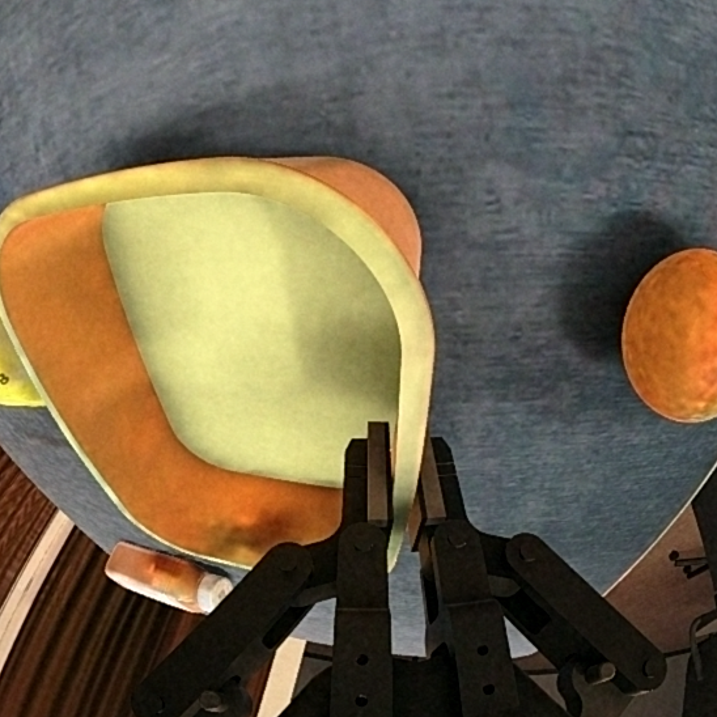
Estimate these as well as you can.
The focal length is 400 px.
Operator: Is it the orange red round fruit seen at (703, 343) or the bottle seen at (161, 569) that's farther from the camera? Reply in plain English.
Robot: The bottle.
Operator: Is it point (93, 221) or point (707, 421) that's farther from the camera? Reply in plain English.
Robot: Point (707, 421).
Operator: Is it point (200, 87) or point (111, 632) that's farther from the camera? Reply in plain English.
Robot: Point (111, 632).
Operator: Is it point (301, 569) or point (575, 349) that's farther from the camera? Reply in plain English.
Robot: Point (575, 349).
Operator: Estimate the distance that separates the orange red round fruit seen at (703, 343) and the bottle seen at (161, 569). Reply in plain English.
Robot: Somewhere around 0.453 m.
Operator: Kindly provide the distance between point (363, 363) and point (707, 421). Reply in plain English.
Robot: The distance is about 0.162 m.
